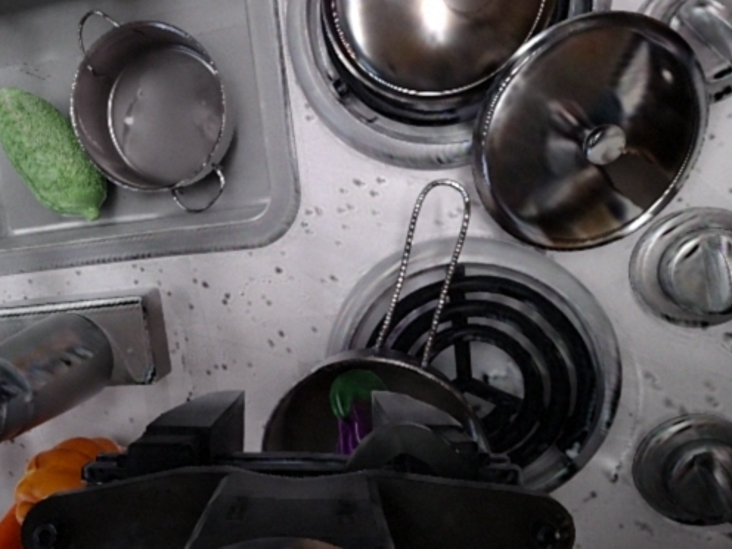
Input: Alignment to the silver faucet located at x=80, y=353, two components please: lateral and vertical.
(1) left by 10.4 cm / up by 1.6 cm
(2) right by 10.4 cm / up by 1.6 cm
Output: 1
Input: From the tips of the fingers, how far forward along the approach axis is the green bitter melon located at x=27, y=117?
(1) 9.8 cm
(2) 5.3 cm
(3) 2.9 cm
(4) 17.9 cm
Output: 1
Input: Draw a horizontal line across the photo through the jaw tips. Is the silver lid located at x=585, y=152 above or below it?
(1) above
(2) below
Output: 1
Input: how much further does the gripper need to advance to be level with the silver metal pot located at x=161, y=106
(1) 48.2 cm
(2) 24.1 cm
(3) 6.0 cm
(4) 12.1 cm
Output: 4
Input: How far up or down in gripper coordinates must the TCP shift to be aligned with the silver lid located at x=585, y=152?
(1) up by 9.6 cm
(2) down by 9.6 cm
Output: 1
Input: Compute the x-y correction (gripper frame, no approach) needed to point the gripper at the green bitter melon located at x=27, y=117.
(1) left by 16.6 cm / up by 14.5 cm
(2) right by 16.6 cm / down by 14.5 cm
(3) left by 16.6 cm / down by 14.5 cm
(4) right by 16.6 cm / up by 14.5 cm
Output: 1
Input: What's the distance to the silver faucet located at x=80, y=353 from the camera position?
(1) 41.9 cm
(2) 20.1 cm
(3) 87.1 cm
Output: 2
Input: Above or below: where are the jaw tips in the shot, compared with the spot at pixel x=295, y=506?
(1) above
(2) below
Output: 1
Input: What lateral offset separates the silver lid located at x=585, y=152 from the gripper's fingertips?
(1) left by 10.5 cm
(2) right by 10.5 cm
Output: 2
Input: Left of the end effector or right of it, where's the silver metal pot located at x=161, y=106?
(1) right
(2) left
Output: 2
